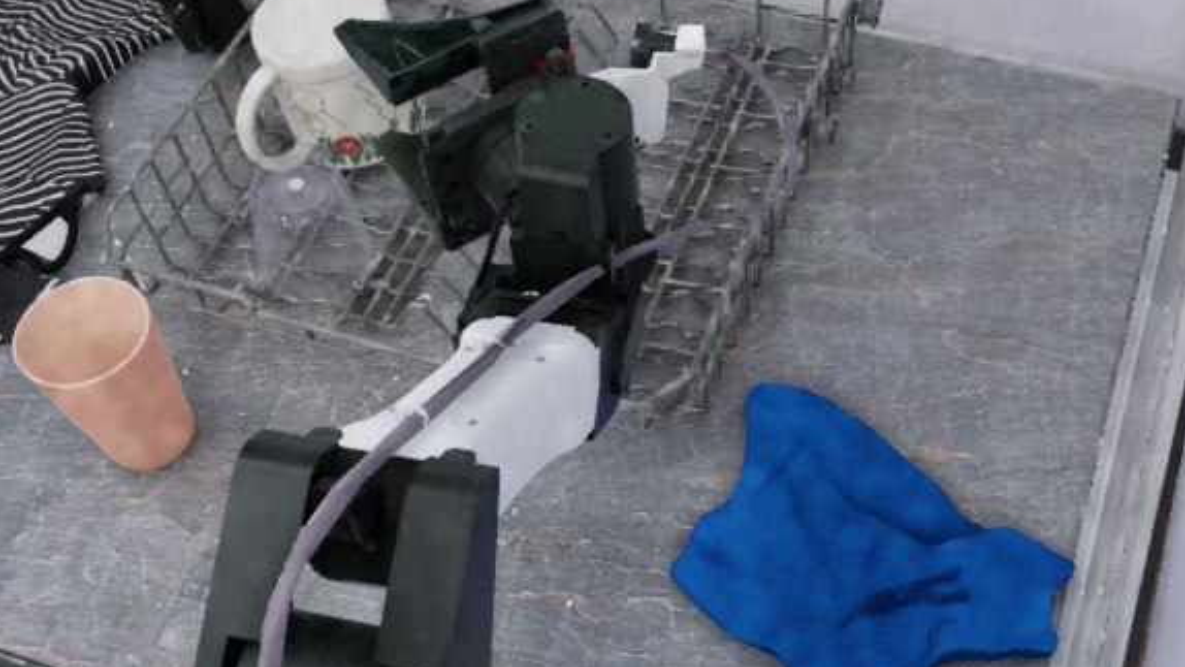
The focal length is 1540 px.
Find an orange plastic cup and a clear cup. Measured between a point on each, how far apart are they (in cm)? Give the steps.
Orange plastic cup: at (73, 350), depth: about 104.8 cm
Clear cup: at (321, 228), depth: about 108.9 cm
Difference in the image plane: about 18.1 cm
Depth difference = 108.9 - 104.8 = 4.1 cm
Straight-line distance = sqrt(difference in the image plane^2 + depth difference^2) = sqrt(18.1^2 + 4.1^2) = 18.6 cm
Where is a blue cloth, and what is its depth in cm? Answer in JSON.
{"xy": [923, 595], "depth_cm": 98.5}
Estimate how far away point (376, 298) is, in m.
1.15
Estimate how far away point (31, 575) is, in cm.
104.3
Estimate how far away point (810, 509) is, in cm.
102.7
